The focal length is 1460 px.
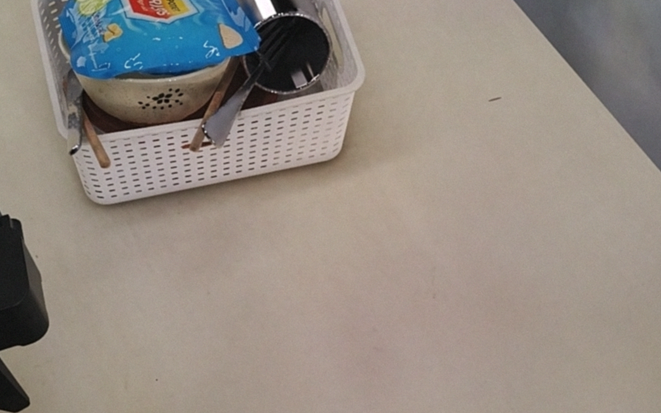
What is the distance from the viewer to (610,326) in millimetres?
1013

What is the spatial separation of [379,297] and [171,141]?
181 millimetres

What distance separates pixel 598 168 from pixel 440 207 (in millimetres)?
126

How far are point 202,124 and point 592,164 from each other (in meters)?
0.316

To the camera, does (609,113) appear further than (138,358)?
Yes

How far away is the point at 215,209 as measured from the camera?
1056 millimetres

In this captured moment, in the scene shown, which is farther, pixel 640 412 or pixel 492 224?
pixel 492 224

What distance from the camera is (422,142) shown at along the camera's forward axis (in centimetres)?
109.7

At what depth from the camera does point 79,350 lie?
98.7cm

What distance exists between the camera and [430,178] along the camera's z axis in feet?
3.540

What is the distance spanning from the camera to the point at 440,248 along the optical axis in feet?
3.427

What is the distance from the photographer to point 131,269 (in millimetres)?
1025

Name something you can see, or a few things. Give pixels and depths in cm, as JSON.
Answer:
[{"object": "silver metal cutlery", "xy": [76, 113], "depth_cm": 98.7}, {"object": "brown wooden utensil", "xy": [94, 141], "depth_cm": 93.5}, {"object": "silver fork", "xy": [215, 129], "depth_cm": 95.2}]

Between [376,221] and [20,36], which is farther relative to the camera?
[20,36]

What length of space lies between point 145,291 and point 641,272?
1.156 ft

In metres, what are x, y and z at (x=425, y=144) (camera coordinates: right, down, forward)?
(0.071, -0.047, 1.097)

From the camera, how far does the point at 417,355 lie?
0.995m

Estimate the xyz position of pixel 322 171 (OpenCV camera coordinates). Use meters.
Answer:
(-0.006, -0.026, 1.079)
